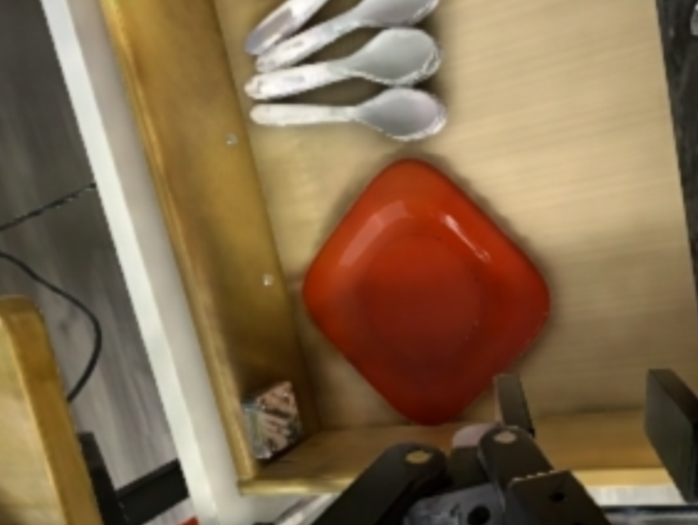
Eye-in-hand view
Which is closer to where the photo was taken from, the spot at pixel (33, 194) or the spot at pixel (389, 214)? The spot at pixel (389, 214).
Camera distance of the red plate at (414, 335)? 42 cm.
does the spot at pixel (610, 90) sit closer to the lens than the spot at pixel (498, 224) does Yep.
